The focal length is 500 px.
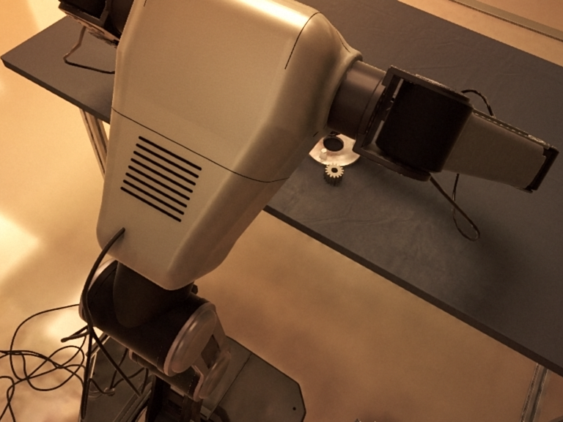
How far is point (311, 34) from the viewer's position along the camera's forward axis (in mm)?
536

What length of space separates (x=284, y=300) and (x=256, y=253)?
0.780ft

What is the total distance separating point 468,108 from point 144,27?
1.272 ft

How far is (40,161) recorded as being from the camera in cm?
224.7

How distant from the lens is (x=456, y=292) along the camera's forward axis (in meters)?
0.987

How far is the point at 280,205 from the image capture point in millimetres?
1073

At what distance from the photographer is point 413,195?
111.7cm

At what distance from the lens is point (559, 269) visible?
1037 millimetres

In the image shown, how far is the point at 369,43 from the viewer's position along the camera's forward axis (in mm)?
1417

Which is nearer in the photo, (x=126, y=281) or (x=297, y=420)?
(x=126, y=281)

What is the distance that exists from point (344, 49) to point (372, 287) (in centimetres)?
154.5

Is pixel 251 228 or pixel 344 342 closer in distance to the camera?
pixel 344 342

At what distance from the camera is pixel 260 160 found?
22.76 inches

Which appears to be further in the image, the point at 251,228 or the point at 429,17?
the point at 251,228

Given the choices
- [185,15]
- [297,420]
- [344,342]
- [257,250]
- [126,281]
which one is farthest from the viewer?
[257,250]

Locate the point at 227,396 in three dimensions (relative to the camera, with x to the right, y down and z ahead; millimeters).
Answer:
(-152, 523, 1400)

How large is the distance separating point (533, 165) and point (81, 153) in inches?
79.56

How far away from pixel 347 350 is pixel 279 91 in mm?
1487

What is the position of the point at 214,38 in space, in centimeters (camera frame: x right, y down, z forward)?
(-7.6, -19.5, 56.3)

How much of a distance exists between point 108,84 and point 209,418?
926 millimetres

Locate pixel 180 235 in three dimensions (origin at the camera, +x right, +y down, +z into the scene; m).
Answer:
(-0.124, 0.030, 0.613)

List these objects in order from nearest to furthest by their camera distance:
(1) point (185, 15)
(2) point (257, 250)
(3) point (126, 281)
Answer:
1. (1) point (185, 15)
2. (3) point (126, 281)
3. (2) point (257, 250)

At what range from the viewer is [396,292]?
2.015 m
